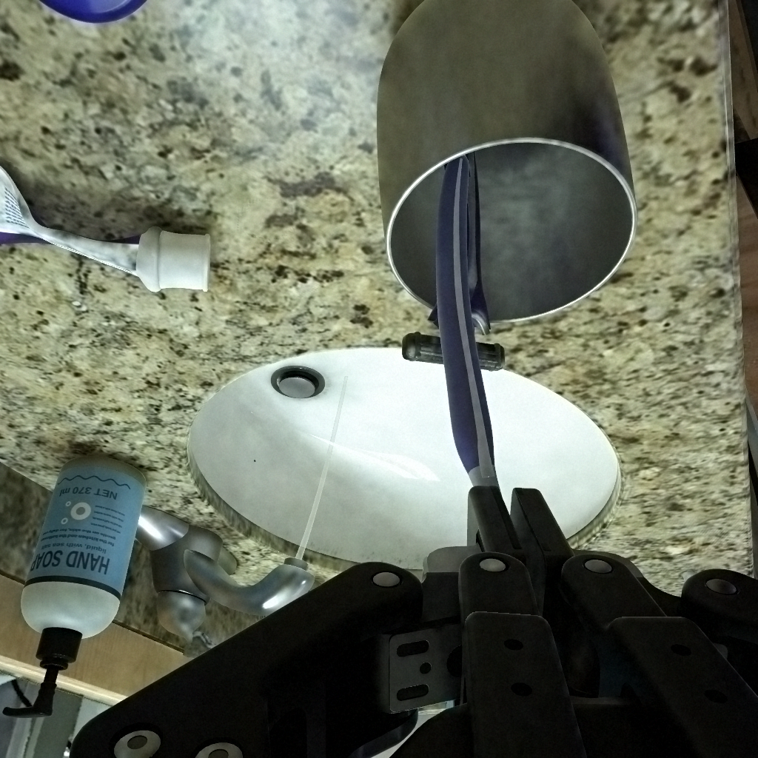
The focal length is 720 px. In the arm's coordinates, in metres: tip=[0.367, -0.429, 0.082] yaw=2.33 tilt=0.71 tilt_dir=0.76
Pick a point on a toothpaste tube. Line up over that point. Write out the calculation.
Toothpaste tube: at (121, 250)
Where the gripper would land: (463, 108)
Error right in the image ≈ -0.154 m
Error up in the image ≈ -0.085 m
Image right, in the arm's axes = (cos(yaw), sin(yaw)) = (cos(2.33), sin(2.33)) = (-0.688, 0.725)
Image up, in the arm's axes = (-sin(yaw), cos(yaw)) = (-0.725, -0.688)
Move = error right · image right + error up · image up = -0.154 · (-0.688, 0.725) + (-0.085) · (-0.725, -0.688) = (0.168, -0.053) m
Target = tip + move = (0.367, -0.429) + (0.168, -0.053) = (0.535, -0.482) m
Length of the move = √(0.168² + (-0.053)²) = 0.176 m
Lined up to begin with (within 0.02 m)? 0.176 ≥ 0.02, so no
